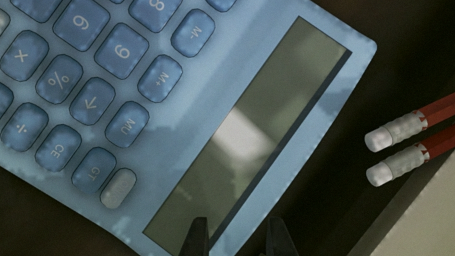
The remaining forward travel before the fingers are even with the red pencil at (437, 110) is 4.8 centimetres.
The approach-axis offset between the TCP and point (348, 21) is 12.2 centimetres.
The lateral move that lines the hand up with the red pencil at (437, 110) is 7.0 centimetres to the right.
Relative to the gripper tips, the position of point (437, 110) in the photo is higher.
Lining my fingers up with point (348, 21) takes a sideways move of 5.5 centimetres to the right.
